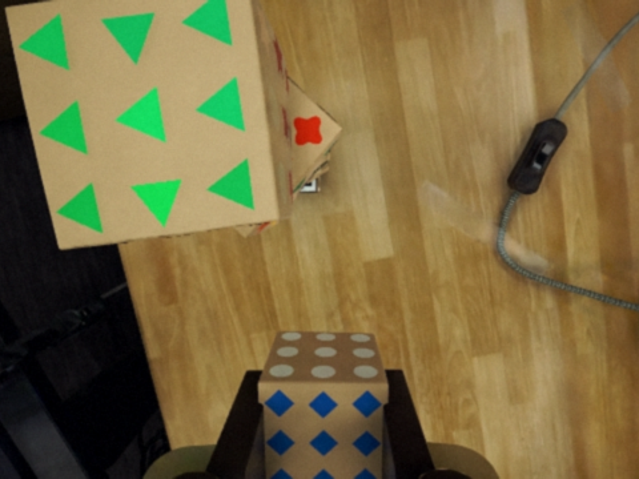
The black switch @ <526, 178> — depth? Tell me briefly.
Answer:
Approximately 28.8 cm.
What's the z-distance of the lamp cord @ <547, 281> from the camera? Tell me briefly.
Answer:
30.1 cm.
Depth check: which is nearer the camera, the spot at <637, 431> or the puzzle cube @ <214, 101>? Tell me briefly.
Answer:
The puzzle cube @ <214, 101>, I think.
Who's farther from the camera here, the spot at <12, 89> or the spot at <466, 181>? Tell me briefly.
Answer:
Probably the spot at <12, 89>.
